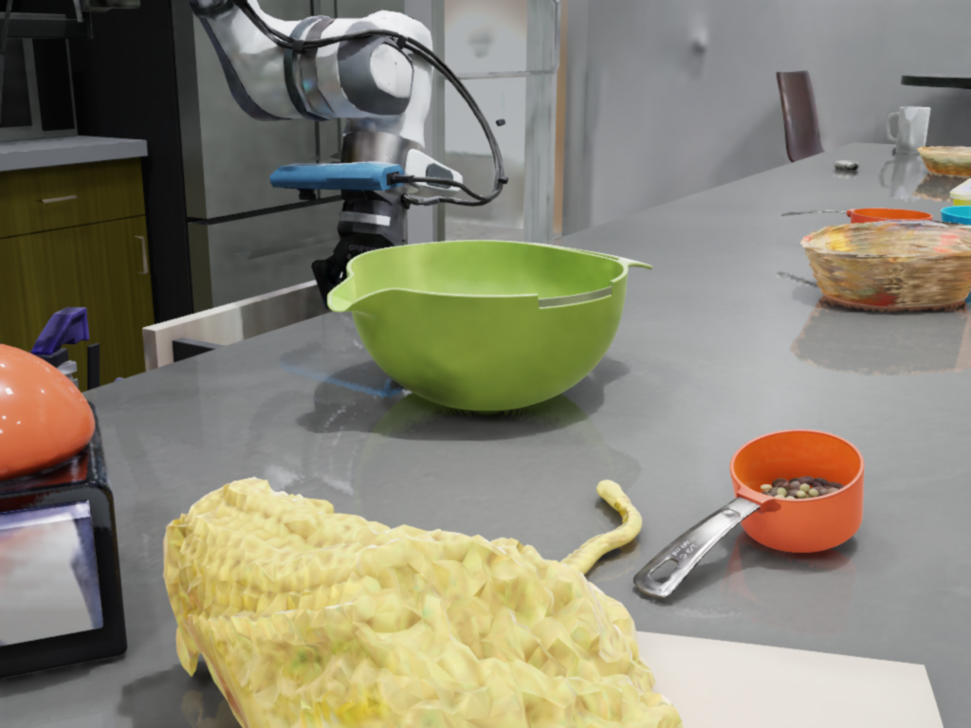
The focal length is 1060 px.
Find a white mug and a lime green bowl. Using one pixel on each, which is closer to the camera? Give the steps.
White mug: pixel (912, 138), depth ≈ 244.9 cm
Lime green bowl: pixel (442, 296), depth ≈ 62.7 cm
Depths: 62.7 < 244.9
Closer to the camera: lime green bowl
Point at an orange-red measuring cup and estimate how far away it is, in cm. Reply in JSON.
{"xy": [786, 520], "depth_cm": 49.1}
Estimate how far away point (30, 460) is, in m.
0.393
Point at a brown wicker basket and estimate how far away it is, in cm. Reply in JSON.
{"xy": [888, 268], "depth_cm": 95.2}
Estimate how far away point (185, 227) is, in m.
2.764
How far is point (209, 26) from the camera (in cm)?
103.9
